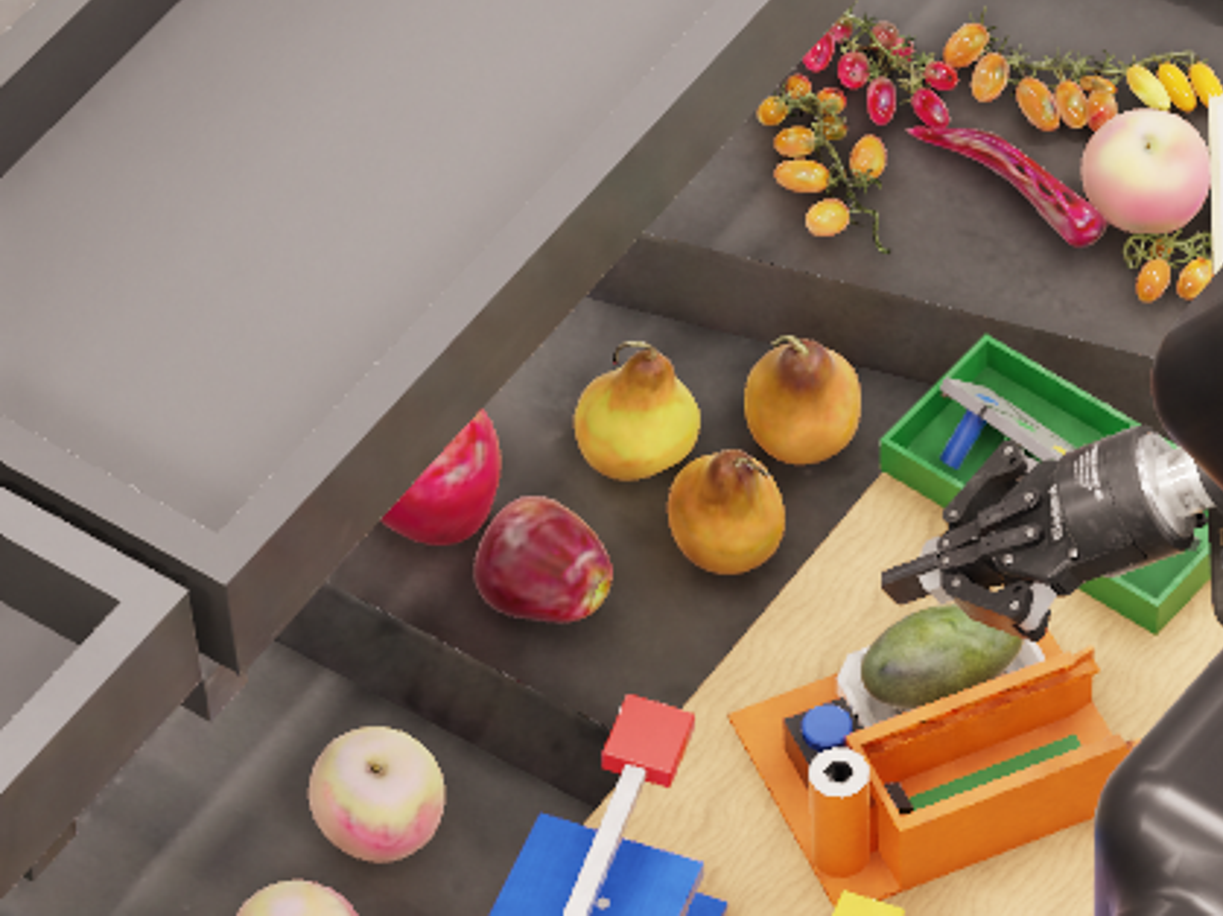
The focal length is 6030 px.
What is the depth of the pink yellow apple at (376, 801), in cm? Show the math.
Physical size ≈ 8.2 cm
Edge pixels: (376, 727), (376, 862)
Apparent size = 862 - 727 = 135 px
Distance from the camera = focal length * physical size / apparent size = 6030 * 8.2 / 135 = 366.3 cm
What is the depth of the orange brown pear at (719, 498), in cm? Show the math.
Physical size ≈ 7.7 cm
Edge pixels: (699, 458), (754, 568)
Apparent size = sqrt((754 - 699)^2 + (568 - 458)^2) = 123 px
Distance from the camera = focal length * physical size / apparent size = 6030 * 7.7 / 123 = 377.5 cm
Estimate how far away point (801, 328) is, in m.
3.91
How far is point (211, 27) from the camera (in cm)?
338.1
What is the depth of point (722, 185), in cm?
401.7
